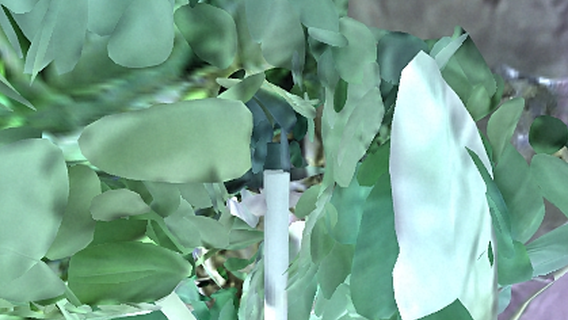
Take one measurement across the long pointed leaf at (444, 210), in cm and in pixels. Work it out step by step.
Real size ≈ 5.5 cm
Endpoints: (394, 213), (489, 209)
Size in pixels = sqrt((489 - 394)^2 + (213 - 209)^2) = 95 px
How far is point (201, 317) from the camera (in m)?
0.205
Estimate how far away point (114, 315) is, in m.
0.156
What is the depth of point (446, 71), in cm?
17.6
